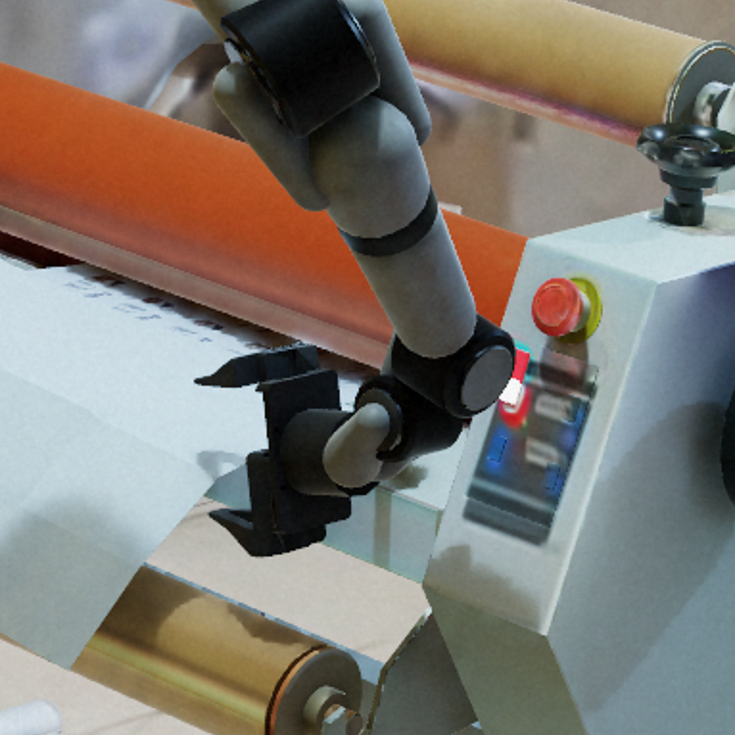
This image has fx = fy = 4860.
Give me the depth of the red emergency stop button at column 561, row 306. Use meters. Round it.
3.2
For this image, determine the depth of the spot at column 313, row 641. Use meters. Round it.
3.3
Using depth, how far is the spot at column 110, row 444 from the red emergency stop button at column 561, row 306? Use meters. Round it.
0.4
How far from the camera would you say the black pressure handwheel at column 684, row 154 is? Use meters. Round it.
3.3
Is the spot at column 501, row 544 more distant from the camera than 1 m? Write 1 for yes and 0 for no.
1
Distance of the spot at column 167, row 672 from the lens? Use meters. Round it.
3.3
